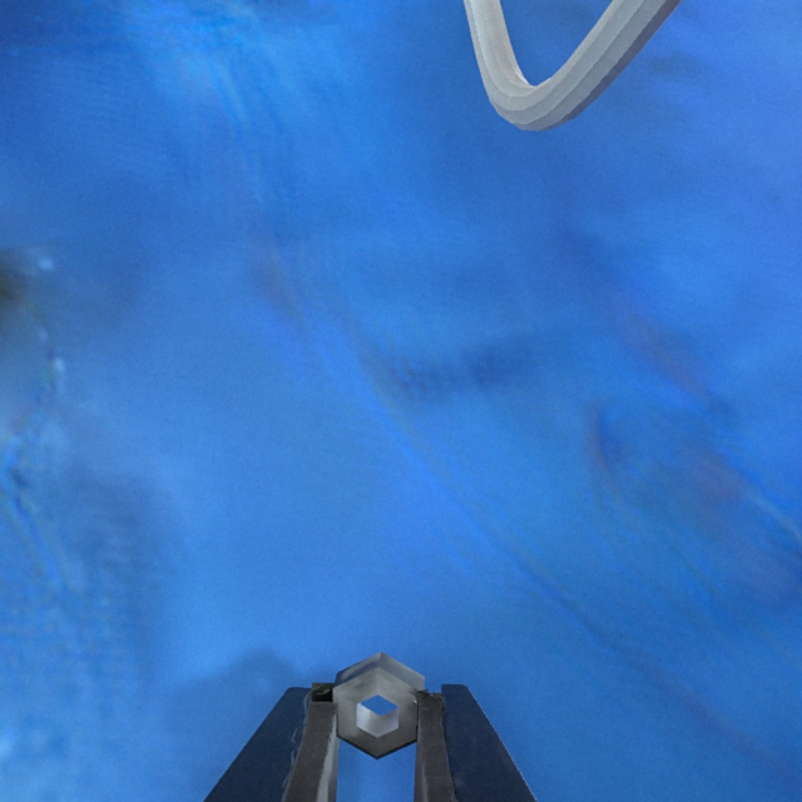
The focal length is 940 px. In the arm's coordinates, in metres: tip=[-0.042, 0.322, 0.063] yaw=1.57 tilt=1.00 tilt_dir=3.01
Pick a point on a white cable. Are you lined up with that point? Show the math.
White cable: at (499, 82)
Spot straight below the gripper: (330, 781)
Gap right in the image ≈ 0.005 m
Gap up in the image ≈ 0.067 m
Image right, in the arm's axes = (cos(yaw), sin(yaw)) = (cos(1.57), sin(1.57)) = (0.001, 1.000)
Image up, in the arm's axes = (-sin(yaw), cos(yaw)) = (-1.000, 0.001)
Move = gap right × image right + gap up × image up = 0.005 × (0.001, 1.000) + 0.067 × (-1.000, 0.001) = (-0.067, 0.005) m
Goal = tip + move = (-0.042, 0.322) + (-0.067, 0.005) = (-0.109, 0.327) m
Distance to move = √((-0.067)² + 0.005²) = 0.067 m
Lined up (within 0.02 m)? 0.067 ≥ 0.02, so no
